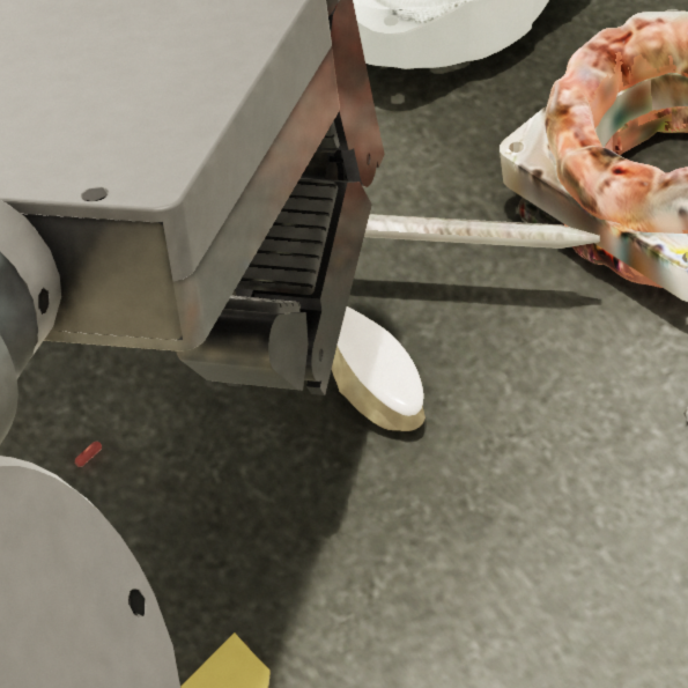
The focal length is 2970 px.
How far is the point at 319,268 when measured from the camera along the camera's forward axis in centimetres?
69.2

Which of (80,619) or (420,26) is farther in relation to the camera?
(420,26)

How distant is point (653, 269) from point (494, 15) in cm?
10.1

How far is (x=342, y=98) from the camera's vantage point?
69.0 centimetres

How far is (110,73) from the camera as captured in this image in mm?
624

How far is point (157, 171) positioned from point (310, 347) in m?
0.109

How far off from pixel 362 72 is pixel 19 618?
1.000 feet

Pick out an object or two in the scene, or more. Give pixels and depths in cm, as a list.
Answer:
- stator (687, 234): 75.6 cm

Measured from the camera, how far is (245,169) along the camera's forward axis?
2.006 ft

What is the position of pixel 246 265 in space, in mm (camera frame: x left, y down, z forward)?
(20, -16, 616)

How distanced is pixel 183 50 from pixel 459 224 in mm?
151

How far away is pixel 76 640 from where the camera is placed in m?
0.429

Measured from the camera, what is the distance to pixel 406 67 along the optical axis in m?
0.832

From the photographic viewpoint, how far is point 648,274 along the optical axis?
76.3 centimetres

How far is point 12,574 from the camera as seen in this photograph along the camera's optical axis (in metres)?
0.421

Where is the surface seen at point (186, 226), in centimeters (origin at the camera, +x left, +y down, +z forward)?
(3.1, -2.3, 58.1)

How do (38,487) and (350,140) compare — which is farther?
(350,140)

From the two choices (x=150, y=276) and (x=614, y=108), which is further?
(x=614, y=108)
